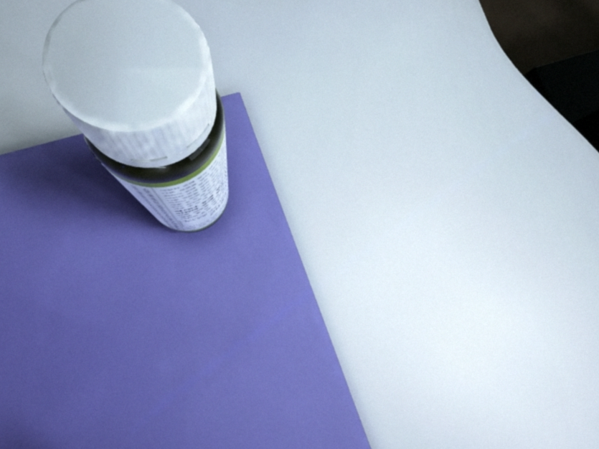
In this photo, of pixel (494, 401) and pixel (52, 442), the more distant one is pixel (494, 401).
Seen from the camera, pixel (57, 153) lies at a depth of 12.4cm.
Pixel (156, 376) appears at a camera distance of 11.9cm.
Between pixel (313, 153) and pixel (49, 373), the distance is 10.3cm.
